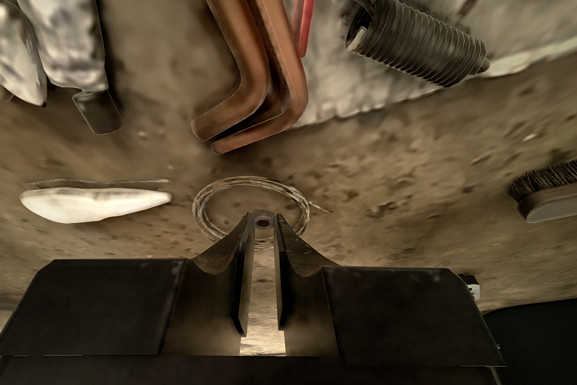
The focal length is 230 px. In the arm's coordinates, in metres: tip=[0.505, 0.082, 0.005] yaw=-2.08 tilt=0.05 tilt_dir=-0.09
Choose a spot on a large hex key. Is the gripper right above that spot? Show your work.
Large hex key: pixel (288, 61)
Where the gripper would land: (264, 185)
Error right in the picture ≈ 0.009 m
Error up in the picture ≈ 0.081 m
Picture right, in the arm's axes = (cos(yaw), sin(yaw)) = (cos(-2.08), sin(-2.08)) = (-0.487, -0.873)
Picture up, in the arm's axes = (-sin(yaw), cos(yaw)) = (0.873, -0.487)
Move = error right × picture right + error up × picture up = 0.009 × (-0.487, -0.873) + 0.081 × (0.873, -0.487) = (0.066, -0.047) m
New position = tip + move = (0.505, 0.082) + (0.066, -0.047) = (0.571, 0.035) m
Length of the move = √(0.066² + (-0.047)²) = 0.081 m
Lined up (within 0.02 m)? 0.081 ≥ 0.02, so no
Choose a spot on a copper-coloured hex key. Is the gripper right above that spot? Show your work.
Copper-coloured hex key: pixel (234, 28)
Where the gripper would land: (264, 185)
Error right in the picture ≈ -0.010 m
Error up in the picture ≈ 0.090 m
Picture right, in the arm's axes = (cos(yaw), sin(yaw)) = (cos(-2.08), sin(-2.08)) = (-0.487, -0.873)
Picture up, in the arm's axes = (-sin(yaw), cos(yaw)) = (0.873, -0.487)
Move = error right × picture right + error up × picture up = -0.010 × (-0.487, -0.873) + 0.090 × (0.873, -0.487) = (0.083, -0.035) m
New position = tip + move = (0.505, 0.082) + (0.083, -0.035) = (0.588, 0.047) m
Length of the move = √(0.083² + (-0.035)²) = 0.090 m
Lined up (within 0.02 m)? 0.090 ≥ 0.02, so no
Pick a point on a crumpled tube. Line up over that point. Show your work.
Crumpled tube: pixel (62, 16)
Where the gripper would land: (264, 185)
Error right in the picture ≈ -0.069 m
Error up in the picture ≈ 0.090 m
Picture right, in the arm's axes = (cos(yaw), sin(yaw)) = (cos(-2.08), sin(-2.08)) = (-0.487, -0.873)
Picture up, in the arm's axes = (-sin(yaw), cos(yaw)) = (0.873, -0.487)
Move = error right × picture right + error up × picture up = -0.069 × (-0.487, -0.873) + 0.090 × (0.873, -0.487) = (0.112, 0.016) m
New position = tip + move = (0.505, 0.082) + (0.112, 0.016) = (0.617, 0.098) m
Length of the move = √(0.112² + 0.016²) = 0.113 m
Lined up before moving (within 0.02 m)? 0.113 ≥ 0.02, so no
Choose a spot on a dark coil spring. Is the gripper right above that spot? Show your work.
Dark coil spring: pixel (446, 54)
Where the gripper would land: (264, 185)
Error right in the picture ≈ 0.061 m
Error up in the picture ≈ 0.085 m
Picture right, in the arm's axes = (cos(yaw), sin(yaw)) = (cos(-2.08), sin(-2.08)) = (-0.487, -0.873)
Picture up, in the arm's axes = (-sin(yaw), cos(yaw)) = (0.873, -0.487)
Move = error right × picture right + error up × picture up = 0.061 × (-0.487, -0.873) + 0.085 × (0.873, -0.487) = (0.044, -0.095) m
New position = tip + move = (0.505, 0.082) + (0.044, -0.095) = (0.549, -0.013) m
Length of the move = √(0.044² + (-0.095)²) = 0.105 m
Lined up (within 0.02 m)? 0.105 ≥ 0.02, so no
